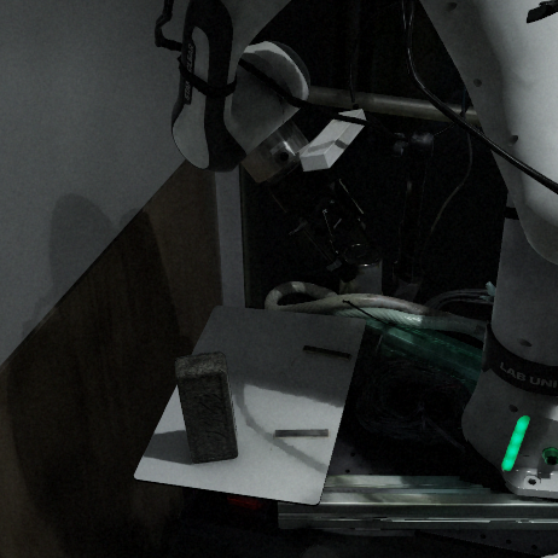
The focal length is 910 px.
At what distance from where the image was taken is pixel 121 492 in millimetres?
1697

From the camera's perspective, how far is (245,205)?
214.5 centimetres

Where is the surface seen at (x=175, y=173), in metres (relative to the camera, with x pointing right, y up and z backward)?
(-0.188, 0.193, -1.664)

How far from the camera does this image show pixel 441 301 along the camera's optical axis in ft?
4.11

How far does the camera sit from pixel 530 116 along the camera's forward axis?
704 millimetres

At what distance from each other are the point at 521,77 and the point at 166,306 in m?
1.13

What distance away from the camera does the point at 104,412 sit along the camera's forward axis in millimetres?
1564

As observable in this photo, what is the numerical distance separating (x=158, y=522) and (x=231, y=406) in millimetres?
1082

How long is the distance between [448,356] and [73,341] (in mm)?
608

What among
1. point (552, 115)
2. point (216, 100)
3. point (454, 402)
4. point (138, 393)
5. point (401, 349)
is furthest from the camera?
point (138, 393)

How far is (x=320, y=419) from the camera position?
1006 millimetres

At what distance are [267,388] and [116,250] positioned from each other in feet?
1.75

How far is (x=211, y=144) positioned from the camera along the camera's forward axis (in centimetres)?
103.0

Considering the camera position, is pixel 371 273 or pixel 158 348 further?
pixel 158 348

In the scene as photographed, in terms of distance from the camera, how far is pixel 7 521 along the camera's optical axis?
132.4 centimetres

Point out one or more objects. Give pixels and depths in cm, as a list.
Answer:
- dark cable coil [378,410]: 106.5 cm
- grey block [203,441]: 94.7 cm
- white board [303,373]: 106.9 cm

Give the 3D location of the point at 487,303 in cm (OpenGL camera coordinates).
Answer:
(28.5, -3.4, -125.0)

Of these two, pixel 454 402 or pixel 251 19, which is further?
pixel 454 402
